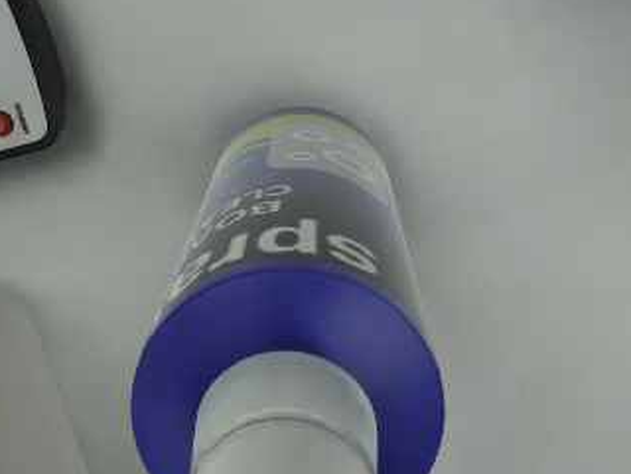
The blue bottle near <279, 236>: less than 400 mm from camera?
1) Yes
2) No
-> 1
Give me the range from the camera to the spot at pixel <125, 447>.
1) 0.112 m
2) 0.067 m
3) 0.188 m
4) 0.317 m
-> 4
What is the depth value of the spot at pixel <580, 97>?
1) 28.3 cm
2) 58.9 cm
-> 1
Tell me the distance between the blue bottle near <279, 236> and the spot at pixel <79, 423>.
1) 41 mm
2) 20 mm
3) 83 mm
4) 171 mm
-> 4
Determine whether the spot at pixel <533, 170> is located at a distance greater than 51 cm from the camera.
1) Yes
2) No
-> 2
